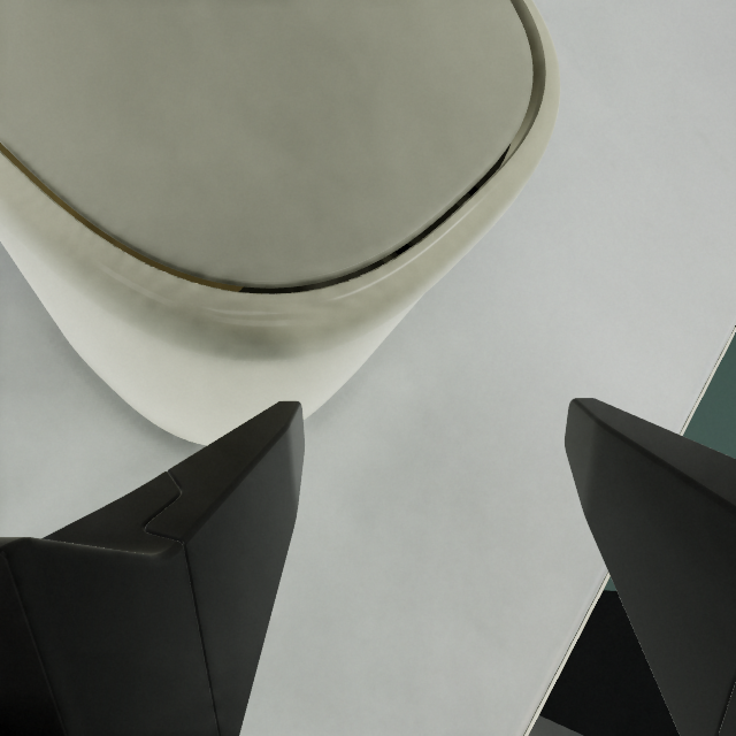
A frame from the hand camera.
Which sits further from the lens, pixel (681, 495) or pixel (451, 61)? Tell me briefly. I think pixel (451, 61).
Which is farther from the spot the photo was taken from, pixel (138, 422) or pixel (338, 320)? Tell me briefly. It would be pixel (138, 422).
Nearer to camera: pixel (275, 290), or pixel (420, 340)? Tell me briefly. Pixel (275, 290), by the look of it.
